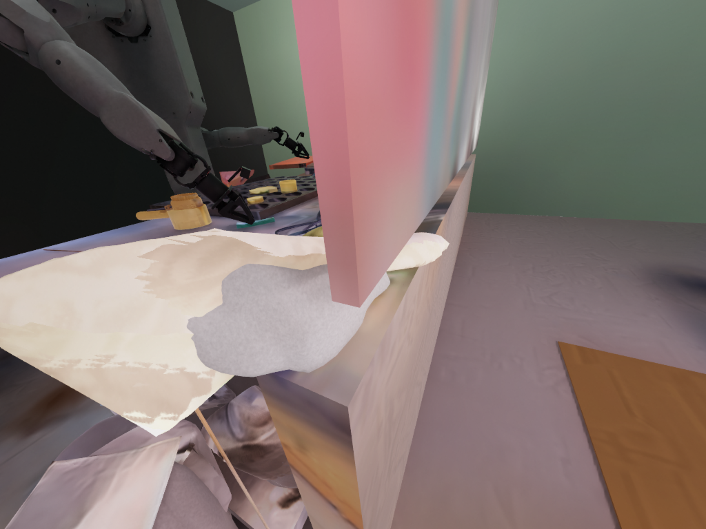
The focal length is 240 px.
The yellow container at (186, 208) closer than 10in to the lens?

nope

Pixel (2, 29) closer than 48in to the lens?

yep

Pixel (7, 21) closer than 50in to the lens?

yep

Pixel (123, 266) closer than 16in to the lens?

yep

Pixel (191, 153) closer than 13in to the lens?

nope

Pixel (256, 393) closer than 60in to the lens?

yep

